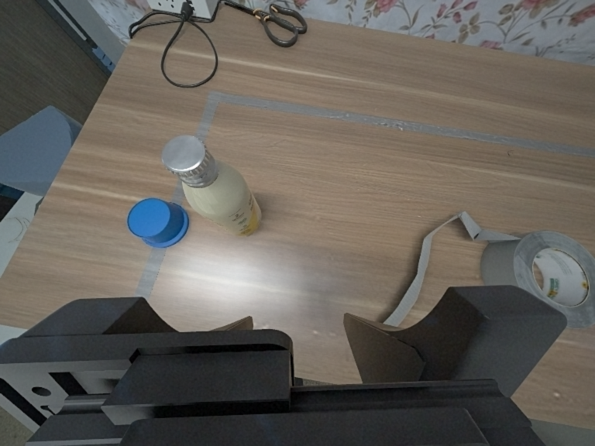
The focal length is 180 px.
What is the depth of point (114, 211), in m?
0.309
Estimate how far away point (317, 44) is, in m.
0.419
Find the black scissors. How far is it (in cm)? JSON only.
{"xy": [263, 20], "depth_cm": 41.4}
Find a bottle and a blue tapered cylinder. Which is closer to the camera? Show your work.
Bottle: at (232, 196), depth: about 18.5 cm
Blue tapered cylinder: at (162, 225), depth: about 27.2 cm
Comparison: 18.5 < 27.2
Answer: bottle
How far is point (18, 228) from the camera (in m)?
0.827
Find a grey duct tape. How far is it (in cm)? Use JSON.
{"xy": [569, 266], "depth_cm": 27.7}
